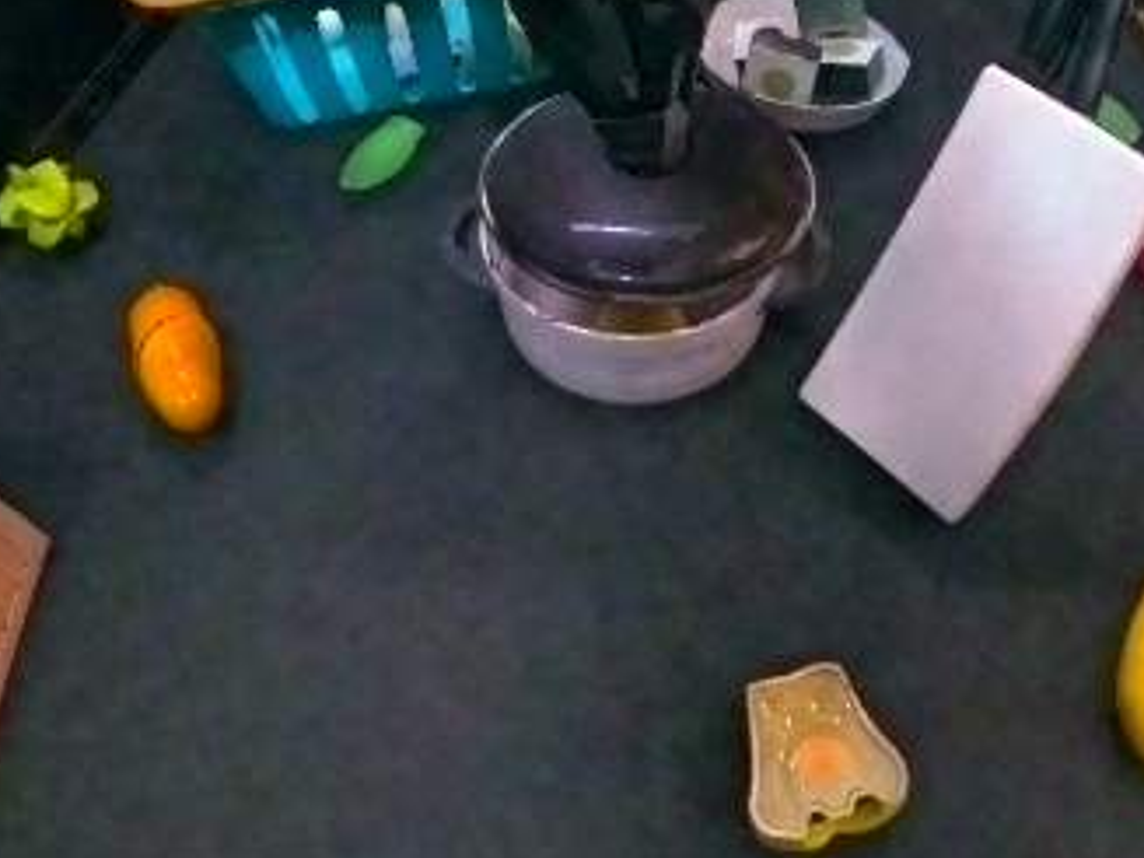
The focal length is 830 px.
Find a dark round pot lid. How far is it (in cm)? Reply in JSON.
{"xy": [603, 229], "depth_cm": 26.5}
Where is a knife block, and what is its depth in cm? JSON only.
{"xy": [988, 355], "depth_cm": 23.3}
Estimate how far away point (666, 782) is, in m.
0.24
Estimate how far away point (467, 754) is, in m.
0.25
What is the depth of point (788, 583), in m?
0.27
